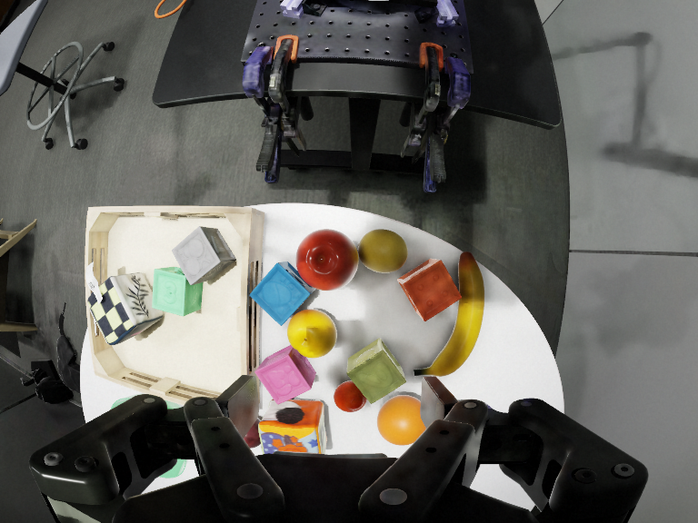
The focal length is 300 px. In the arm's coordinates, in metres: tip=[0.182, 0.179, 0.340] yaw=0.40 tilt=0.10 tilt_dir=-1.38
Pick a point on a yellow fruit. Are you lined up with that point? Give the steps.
Yellow fruit: pixel (312, 322)
Going straight down, the gripper lands at: (349, 300)
Error right in the image ≈ -0.043 m
Error up in the image ≈ -0.017 m
Image right, in the arm's axes = (cos(yaw), sin(yaw)) = (cos(0.40), sin(0.40)) = (0.921, 0.389)
Image up, in the arm's axes = (-sin(yaw), cos(yaw)) = (-0.389, 0.921)
Move = error right × image right + error up × image up = -0.043 × (0.921, 0.389) + (-0.017) × (-0.389, 0.921) = (-0.033, -0.032) m
New position = tip + move = (0.182, 0.179) + (-0.033, -0.032) = (0.149, 0.147) m
Distance to move = √((-0.033)² + (-0.032)²) = 0.046 m
Lined up (within 0.02 m)? 0.046 ≥ 0.02, so no
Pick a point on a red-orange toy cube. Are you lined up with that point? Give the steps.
Red-orange toy cube: pixel (430, 298)
Going straight down, the gripper lands at: (349, 300)
Error right in the image ≈ 0.097 m
Error up in the image ≈ 0.011 m
Image right, in the arm's axes = (cos(yaw), sin(yaw)) = (cos(0.40), sin(0.40)) = (0.921, 0.389)
Image up, in the arm's axes = (-sin(yaw), cos(yaw)) = (-0.389, 0.921)
Move = error right × image right + error up × image up = 0.097 × (0.921, 0.389) + 0.011 × (-0.389, 0.921) = (0.085, 0.048) m
New position = tip + move = (0.182, 0.179) + (0.085, 0.048) = (0.267, 0.227) m
Distance to move = √(0.085² + 0.048²) = 0.098 m
Lined up (within 0.02 m)? 0.098 ≥ 0.02, so no
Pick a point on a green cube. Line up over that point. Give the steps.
Green cube: pixel (169, 285)
Going straight down, the gripper lands at: (349, 300)
Error right in the image ≈ -0.235 m
Error up in the image ≈ 0.024 m
Image right, in the arm's axes = (cos(yaw), sin(yaw)) = (cos(0.40), sin(0.40)) = (0.921, 0.389)
Image up, in the arm's axes = (-sin(yaw), cos(yaw)) = (-0.389, 0.921)
Move = error right × image right + error up × image up = -0.235 × (0.921, 0.389) + 0.024 × (-0.389, 0.921) = (-0.226, -0.069) m
New position = tip + move = (0.182, 0.179) + (-0.226, -0.069) = (-0.044, 0.110) m
Distance to move = √((-0.226)² + (-0.069)²) = 0.236 m
Lined up to begin with (within 0.02 m)? 0.236 ≥ 0.02, so no
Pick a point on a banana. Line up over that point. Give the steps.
Banana: pixel (467, 268)
Going straight down, the gripper lands at: (349, 300)
Error right in the image ≈ 0.151 m
Error up in the image ≈ 0.045 m
Image right, in the arm's axes = (cos(yaw), sin(yaw)) = (cos(0.40), sin(0.40)) = (0.921, 0.389)
Image up, in the arm's axes = (-sin(yaw), cos(yaw)) = (-0.389, 0.921)
Move = error right × image right + error up × image up = 0.151 × (0.921, 0.389) + 0.045 × (-0.389, 0.921) = (0.122, 0.100) m
New position = tip + move = (0.182, 0.179) + (0.122, 0.100) = (0.304, 0.279) m
Distance to move = √(0.122² + 0.100²) = 0.158 m
Lined up to begin with (within 0.02 m)? 0.158 ≥ 0.02, so no
